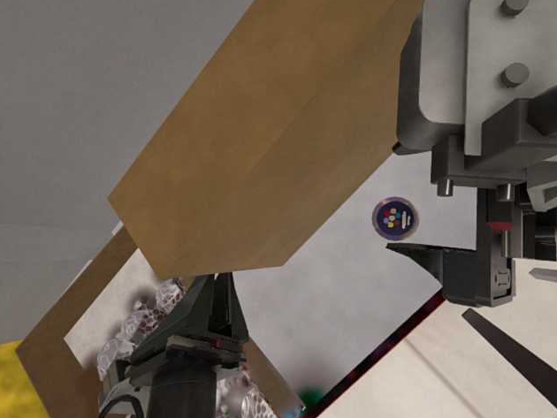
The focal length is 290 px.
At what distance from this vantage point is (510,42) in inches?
3.02

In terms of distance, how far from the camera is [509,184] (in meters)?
0.084

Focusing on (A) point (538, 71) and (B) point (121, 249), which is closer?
(A) point (538, 71)

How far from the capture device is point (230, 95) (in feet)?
0.615

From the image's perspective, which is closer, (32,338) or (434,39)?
(434,39)

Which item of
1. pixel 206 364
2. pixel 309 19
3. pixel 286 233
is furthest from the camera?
pixel 286 233

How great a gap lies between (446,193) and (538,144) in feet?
0.087

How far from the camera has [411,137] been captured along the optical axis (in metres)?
0.094

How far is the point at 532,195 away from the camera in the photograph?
98mm

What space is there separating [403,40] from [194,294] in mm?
264

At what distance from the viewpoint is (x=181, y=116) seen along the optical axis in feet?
0.663

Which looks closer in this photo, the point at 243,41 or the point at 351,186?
the point at 243,41

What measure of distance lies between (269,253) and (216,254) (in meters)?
0.100

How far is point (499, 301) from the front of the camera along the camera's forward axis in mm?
121

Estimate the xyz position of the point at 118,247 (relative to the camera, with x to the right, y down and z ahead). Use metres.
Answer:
(-0.255, 0.062, 0.468)

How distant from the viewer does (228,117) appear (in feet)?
0.610

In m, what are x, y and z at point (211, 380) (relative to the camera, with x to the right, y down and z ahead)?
(-0.059, 0.151, 0.258)

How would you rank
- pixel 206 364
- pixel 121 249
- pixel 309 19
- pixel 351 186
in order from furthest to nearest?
pixel 121 249 > pixel 351 186 > pixel 206 364 > pixel 309 19

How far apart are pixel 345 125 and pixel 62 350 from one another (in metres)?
0.609

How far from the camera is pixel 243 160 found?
0.584 ft

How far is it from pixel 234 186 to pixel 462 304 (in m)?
0.129

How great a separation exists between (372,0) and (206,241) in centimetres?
17.4

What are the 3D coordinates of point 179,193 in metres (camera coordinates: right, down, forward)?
(-0.066, -0.011, 0.195)
